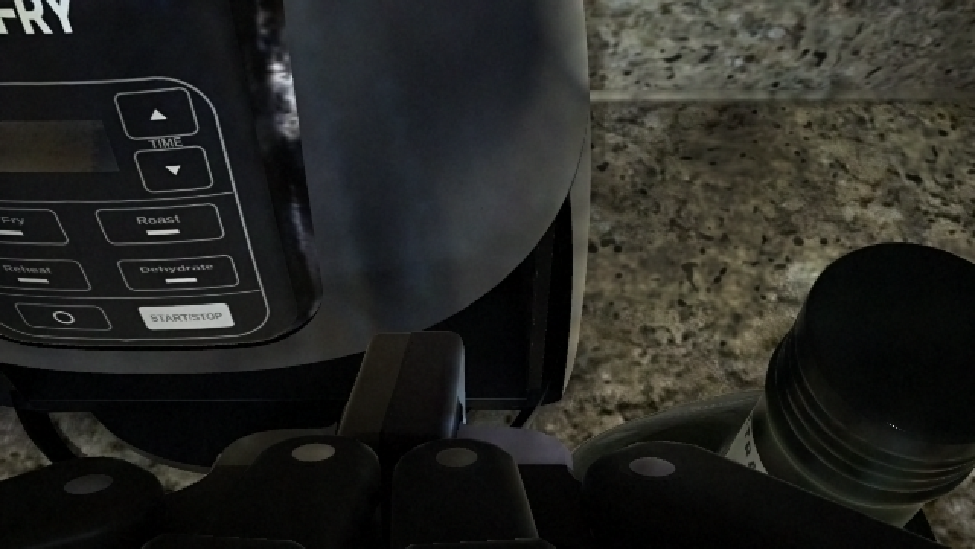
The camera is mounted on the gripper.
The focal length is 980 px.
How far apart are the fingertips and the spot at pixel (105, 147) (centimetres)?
The distance from the fingertips to the spot at pixel (105, 147) is 11.5 centimeters.
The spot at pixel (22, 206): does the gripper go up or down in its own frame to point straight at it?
In the tool frame, pointing straight at the spot at pixel (22, 206) requires the gripper to move up.
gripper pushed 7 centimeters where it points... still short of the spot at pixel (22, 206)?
yes
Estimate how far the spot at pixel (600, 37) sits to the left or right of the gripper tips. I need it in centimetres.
The sideways correction needed to align the end effector with the spot at pixel (600, 37) is 7.2 centimeters right.
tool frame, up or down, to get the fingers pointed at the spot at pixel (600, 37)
In the tool frame, pointing straight at the spot at pixel (600, 37) requires the gripper to move up.
